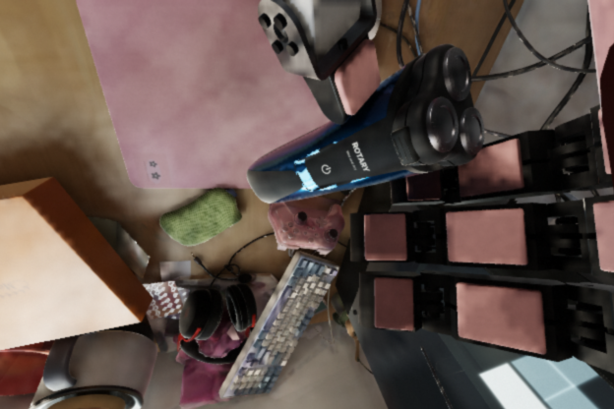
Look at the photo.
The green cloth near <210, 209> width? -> Somewhere near 7.8 cm.
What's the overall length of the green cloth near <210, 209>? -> Maybe 13.7 cm.
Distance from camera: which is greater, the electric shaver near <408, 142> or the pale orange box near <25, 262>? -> Farther: the pale orange box
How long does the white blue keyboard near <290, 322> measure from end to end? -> 38.3 cm.
